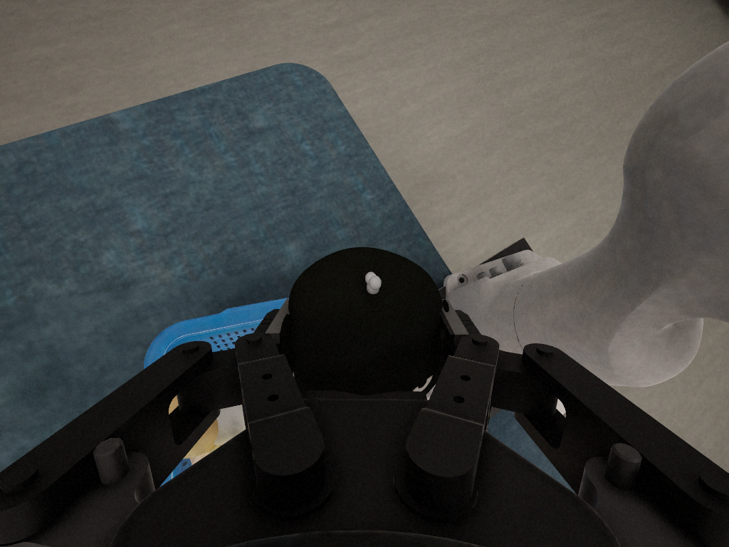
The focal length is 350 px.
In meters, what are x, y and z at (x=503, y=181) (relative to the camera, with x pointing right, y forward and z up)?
(0.609, 1.516, 0.403)

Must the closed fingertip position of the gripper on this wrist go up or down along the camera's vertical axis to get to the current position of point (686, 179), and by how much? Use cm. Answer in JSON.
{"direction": "up", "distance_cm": 6.3}

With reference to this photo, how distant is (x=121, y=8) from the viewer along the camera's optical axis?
131.0cm

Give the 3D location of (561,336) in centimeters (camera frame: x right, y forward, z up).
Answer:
(15.5, 27.3, -5.0)

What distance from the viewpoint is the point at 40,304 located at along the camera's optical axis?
38.0 centimetres

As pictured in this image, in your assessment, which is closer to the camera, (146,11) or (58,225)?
(58,225)

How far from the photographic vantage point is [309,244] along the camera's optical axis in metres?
0.47

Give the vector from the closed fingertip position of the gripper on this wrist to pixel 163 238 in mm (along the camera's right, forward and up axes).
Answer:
(-249, 271, 65)

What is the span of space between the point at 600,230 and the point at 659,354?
1613 millimetres

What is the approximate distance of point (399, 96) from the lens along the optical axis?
1.50 metres

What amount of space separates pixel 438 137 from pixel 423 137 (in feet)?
0.24

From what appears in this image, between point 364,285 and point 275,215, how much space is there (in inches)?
14.75

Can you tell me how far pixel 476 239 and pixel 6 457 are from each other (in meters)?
1.38

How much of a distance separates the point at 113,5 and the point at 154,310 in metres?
1.55

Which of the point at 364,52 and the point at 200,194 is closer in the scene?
the point at 200,194

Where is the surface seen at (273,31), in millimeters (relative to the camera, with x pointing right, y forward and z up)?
(-377, 1441, 1004)

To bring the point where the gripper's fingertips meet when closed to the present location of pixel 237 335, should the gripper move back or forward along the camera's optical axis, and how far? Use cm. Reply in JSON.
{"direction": "forward", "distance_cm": 18.6}

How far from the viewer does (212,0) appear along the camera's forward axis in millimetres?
1411

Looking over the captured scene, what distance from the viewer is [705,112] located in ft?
0.47

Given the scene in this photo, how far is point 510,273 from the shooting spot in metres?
0.40

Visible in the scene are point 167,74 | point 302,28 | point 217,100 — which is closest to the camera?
point 217,100

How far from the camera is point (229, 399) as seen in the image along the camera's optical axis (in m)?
0.11

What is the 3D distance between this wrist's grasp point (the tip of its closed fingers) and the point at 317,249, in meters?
0.32

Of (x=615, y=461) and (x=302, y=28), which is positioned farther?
(x=302, y=28)

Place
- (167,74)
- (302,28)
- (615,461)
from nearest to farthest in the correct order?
(615,461) < (167,74) < (302,28)

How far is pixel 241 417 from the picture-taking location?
0.15m
